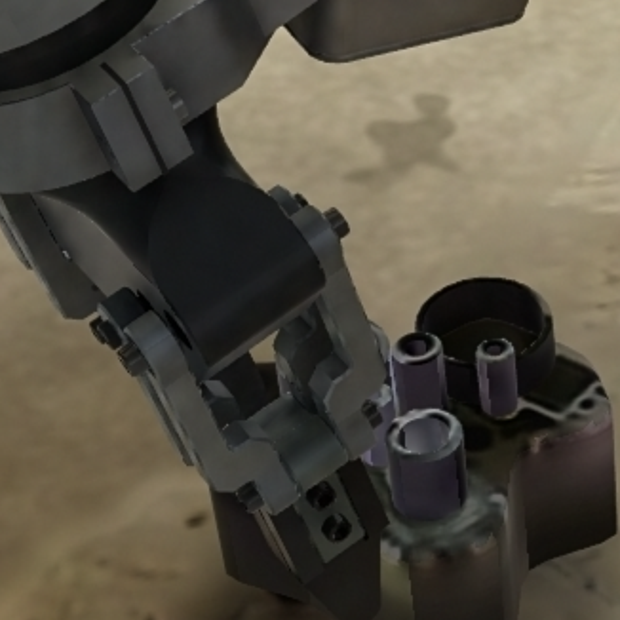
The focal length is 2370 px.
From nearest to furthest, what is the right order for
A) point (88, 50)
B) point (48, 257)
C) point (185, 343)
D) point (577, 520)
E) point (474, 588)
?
1. point (88, 50)
2. point (185, 343)
3. point (48, 257)
4. point (474, 588)
5. point (577, 520)

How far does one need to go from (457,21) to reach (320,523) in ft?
0.325

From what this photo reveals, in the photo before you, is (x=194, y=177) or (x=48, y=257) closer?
(x=194, y=177)

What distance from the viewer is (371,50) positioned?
391 mm

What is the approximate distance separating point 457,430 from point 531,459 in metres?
0.033

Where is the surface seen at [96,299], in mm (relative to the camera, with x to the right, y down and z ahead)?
(-40, -2, 449)

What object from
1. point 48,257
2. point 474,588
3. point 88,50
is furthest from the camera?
point 474,588

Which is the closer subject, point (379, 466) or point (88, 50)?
point (88, 50)

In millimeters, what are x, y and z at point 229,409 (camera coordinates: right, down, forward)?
(-14, 17, 410)

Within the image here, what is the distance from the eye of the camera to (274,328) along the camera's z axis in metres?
0.392

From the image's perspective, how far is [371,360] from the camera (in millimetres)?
403

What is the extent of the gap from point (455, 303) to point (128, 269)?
222 mm

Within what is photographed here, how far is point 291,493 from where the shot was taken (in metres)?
0.409

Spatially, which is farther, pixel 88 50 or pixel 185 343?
pixel 185 343

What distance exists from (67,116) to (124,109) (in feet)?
0.036

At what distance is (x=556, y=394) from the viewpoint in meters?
0.576

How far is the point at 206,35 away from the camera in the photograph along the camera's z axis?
0.366 m

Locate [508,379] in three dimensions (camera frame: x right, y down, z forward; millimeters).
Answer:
(48, 17, 566)

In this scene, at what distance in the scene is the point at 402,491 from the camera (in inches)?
21.49

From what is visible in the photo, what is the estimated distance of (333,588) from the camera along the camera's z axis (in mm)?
457

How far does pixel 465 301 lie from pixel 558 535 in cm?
6.3

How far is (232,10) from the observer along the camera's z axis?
0.370 m
